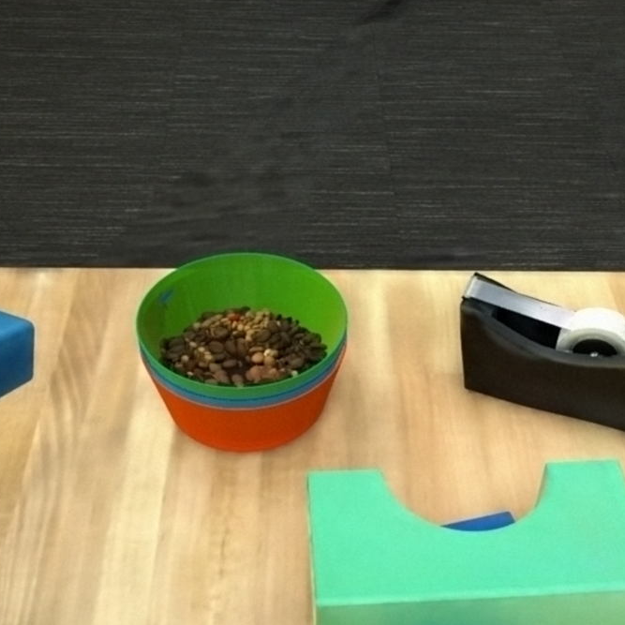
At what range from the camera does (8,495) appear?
545mm

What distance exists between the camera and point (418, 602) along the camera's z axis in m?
0.406

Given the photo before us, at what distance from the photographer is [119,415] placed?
1.943ft

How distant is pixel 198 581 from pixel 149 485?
71 millimetres

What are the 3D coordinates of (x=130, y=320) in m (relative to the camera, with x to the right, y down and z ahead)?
(-0.120, 0.006, 0.659)

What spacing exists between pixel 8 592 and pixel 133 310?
22.4 centimetres

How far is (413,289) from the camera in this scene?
68.8 cm

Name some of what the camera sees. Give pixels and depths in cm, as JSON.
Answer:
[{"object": "black tape dispenser", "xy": [513, 332], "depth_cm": 57.2}, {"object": "large green arch block", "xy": [424, 571], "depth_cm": 41.7}, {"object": "blue bowl", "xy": [177, 391], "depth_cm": 53.4}, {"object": "green bowl", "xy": [282, 275], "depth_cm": 61.0}, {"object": "orange bowl", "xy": [288, 427], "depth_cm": 55.6}]

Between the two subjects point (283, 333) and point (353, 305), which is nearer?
point (283, 333)

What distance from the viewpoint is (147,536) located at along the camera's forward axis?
20.63 inches

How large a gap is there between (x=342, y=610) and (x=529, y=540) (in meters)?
0.090

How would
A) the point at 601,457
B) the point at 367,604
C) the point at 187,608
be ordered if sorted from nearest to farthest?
the point at 367,604 < the point at 187,608 < the point at 601,457

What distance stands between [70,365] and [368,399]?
7.40 inches

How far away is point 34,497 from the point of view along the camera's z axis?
0.544m

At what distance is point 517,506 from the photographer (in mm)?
540

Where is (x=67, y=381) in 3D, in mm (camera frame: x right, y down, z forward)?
(-150, 43, 614)

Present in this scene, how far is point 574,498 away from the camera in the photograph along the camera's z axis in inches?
17.68

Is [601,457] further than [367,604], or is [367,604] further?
[601,457]
